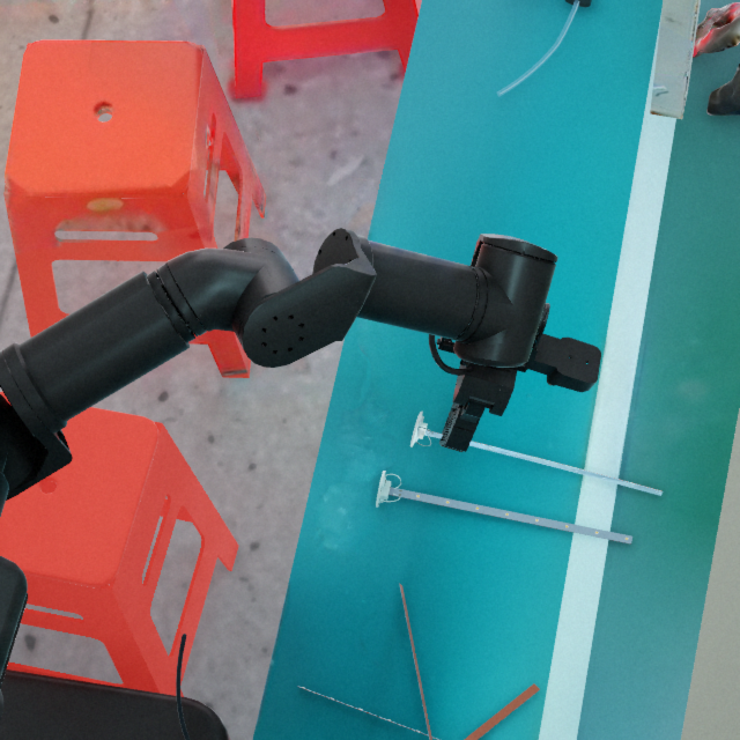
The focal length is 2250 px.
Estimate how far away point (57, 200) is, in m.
3.110
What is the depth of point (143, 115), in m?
3.141
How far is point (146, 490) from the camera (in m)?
2.889
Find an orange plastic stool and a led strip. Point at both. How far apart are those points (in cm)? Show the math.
Orange plastic stool: at (157, 152), depth ≈ 311.0 cm
Led strip: at (634, 486), depth ≈ 253.6 cm
Gap across the image ≈ 73.2 cm
Depth gap = 311.0 - 253.6 = 57.4 cm
Distance = √(gap across the image² + depth gap²) = √(73.2² + 57.4²) = 93.0 cm
